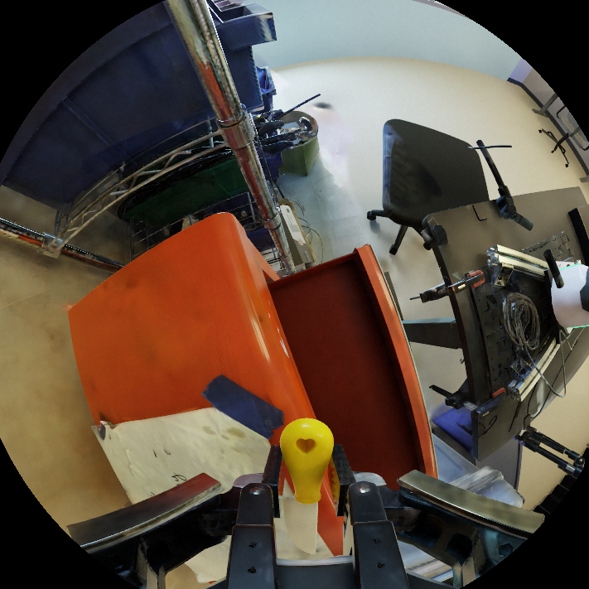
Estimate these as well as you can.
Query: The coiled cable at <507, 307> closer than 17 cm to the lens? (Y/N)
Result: N
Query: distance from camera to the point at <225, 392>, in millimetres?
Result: 151 mm, roughly.
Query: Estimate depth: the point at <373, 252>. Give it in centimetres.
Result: About 29 cm.
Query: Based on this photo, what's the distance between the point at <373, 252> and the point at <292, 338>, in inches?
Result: Roughly 7 in in a straight line.
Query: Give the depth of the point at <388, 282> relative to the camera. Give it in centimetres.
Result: Its depth is about 102 cm.
